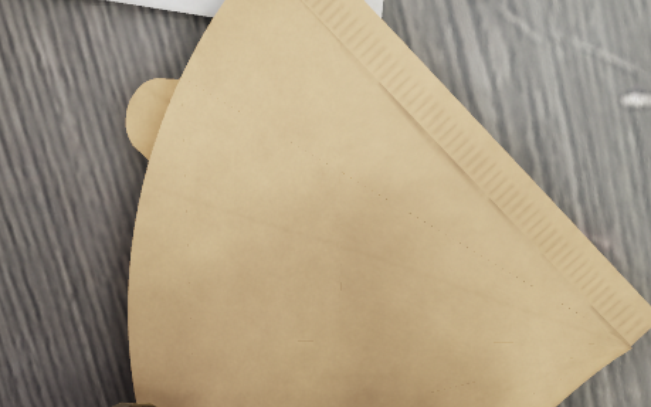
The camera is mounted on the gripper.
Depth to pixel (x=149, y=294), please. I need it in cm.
Roughly 14.1 centimeters.
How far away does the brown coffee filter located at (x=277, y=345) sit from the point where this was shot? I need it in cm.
Depth: 14.4 centimeters.
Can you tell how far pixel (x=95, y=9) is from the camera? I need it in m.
0.145 meters from the camera.
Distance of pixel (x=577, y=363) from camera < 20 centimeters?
yes
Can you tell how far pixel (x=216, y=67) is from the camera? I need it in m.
Estimated at 0.138 meters.
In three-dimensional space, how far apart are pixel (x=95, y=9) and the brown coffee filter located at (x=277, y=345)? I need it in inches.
Estimated: 3.3 inches.
